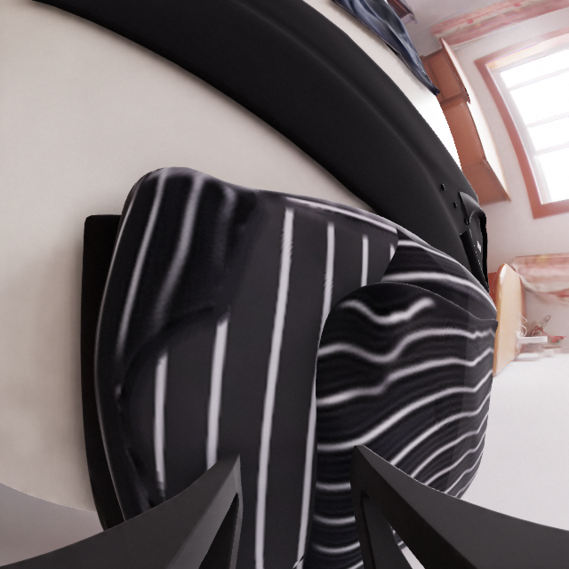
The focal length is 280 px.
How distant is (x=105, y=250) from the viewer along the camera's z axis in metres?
0.094

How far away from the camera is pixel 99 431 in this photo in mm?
84

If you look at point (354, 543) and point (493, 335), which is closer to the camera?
point (354, 543)

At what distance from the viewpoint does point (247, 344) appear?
0.077 metres

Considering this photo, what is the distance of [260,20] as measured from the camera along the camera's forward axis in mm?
169

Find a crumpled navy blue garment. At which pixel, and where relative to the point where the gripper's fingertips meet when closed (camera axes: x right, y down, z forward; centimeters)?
(367, 9), offset (13.9, -53.1, 23.1)

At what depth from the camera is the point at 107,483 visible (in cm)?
8.1

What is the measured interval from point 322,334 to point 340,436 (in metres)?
0.035

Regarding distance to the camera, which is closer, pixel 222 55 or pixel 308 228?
pixel 308 228

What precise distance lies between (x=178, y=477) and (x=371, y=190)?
220mm

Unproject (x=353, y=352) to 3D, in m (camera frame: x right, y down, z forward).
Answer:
(0.022, 0.022, 0.087)

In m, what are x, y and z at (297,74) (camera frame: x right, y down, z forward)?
(0.010, -0.168, 0.183)

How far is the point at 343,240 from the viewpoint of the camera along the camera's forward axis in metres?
0.100

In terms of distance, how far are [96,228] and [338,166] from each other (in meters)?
0.163

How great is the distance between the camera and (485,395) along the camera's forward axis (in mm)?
158

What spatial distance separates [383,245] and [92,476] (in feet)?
0.524

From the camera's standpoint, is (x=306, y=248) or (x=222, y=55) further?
(x=222, y=55)

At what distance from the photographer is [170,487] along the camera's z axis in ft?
0.198
